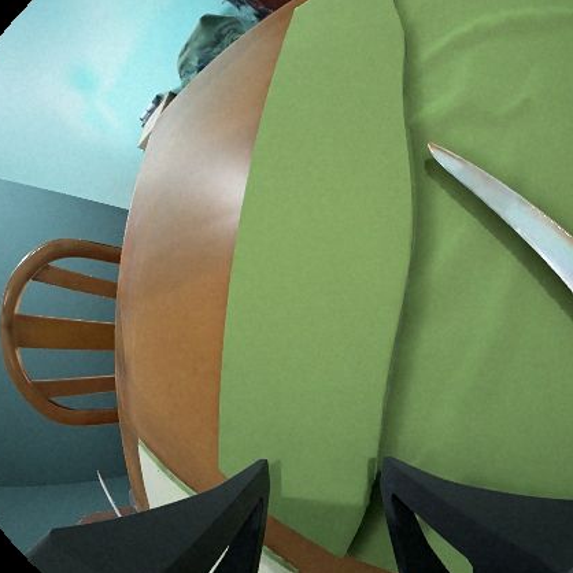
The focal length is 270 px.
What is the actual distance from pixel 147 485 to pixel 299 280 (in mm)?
425

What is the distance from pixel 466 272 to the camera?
88 mm

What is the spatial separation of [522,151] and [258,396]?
0.600ft

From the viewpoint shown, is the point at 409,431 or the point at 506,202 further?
the point at 409,431

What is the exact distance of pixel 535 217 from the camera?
0.211 feet

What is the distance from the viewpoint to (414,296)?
10.1cm

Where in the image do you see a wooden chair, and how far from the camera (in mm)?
(54, 337), 432 mm

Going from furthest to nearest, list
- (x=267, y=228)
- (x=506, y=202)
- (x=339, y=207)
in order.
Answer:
(x=267, y=228) → (x=339, y=207) → (x=506, y=202)

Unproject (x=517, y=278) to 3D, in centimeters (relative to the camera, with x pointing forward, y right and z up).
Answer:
(7.4, 8.3, 0.2)

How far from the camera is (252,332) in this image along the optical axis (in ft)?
0.527

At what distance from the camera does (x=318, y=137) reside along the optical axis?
0.460 ft

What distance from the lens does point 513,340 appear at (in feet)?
0.238

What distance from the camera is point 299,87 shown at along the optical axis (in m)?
0.161

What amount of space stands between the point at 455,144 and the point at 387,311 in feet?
0.264

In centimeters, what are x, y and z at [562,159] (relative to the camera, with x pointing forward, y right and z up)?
(5.9, 10.7, 5.0)

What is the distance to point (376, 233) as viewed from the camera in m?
0.109

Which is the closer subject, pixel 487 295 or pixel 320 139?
pixel 487 295

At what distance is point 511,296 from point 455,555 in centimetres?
12.3
